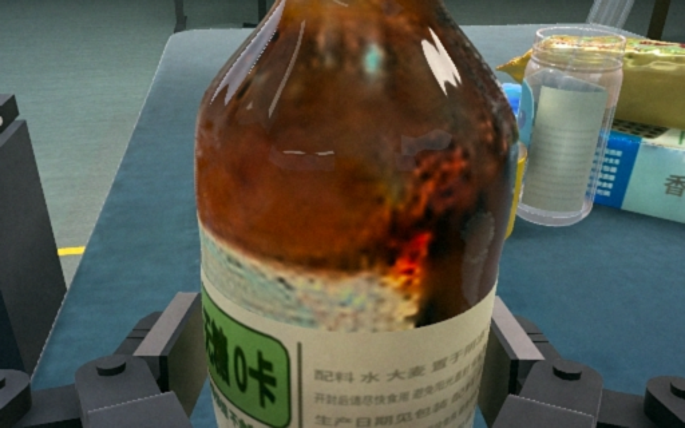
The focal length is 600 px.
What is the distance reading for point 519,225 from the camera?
0.386m

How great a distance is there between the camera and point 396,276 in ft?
0.325

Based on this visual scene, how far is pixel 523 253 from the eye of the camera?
1.166 feet

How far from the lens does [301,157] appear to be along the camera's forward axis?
0.093m

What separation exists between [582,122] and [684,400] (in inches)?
10.72

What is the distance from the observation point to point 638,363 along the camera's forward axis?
0.273m

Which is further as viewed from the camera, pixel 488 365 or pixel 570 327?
pixel 570 327

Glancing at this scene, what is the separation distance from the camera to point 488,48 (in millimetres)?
839

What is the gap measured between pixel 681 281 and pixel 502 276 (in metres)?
0.099

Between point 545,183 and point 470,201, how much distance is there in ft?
0.945

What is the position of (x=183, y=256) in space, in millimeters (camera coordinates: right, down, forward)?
(-92, 24, 346)

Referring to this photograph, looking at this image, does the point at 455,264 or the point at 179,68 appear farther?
the point at 179,68

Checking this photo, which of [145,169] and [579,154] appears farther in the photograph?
[145,169]

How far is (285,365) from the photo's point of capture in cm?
11.0

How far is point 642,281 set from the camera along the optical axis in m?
0.331

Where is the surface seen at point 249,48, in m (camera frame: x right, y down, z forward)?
(-0.016, -0.029, 0.106)
